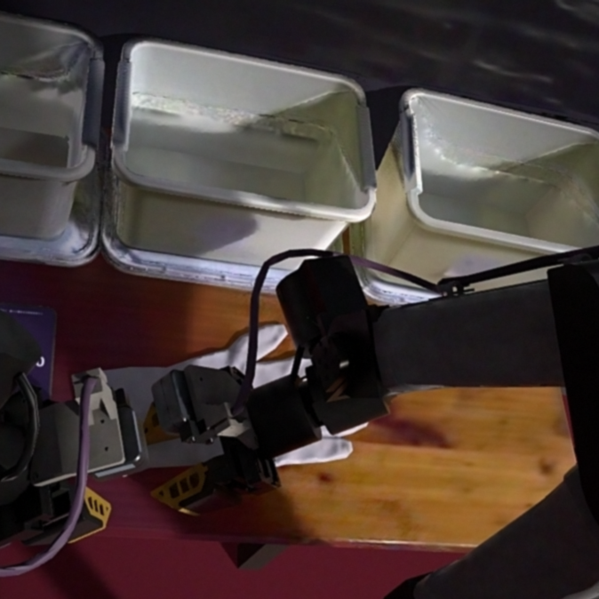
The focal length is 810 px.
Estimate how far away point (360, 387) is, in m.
0.54
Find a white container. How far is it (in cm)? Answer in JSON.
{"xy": [193, 157], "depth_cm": 84.0}
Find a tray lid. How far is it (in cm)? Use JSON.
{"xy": [86, 218], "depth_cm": 77.4}
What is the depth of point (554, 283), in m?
0.34
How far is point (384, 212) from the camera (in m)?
0.82
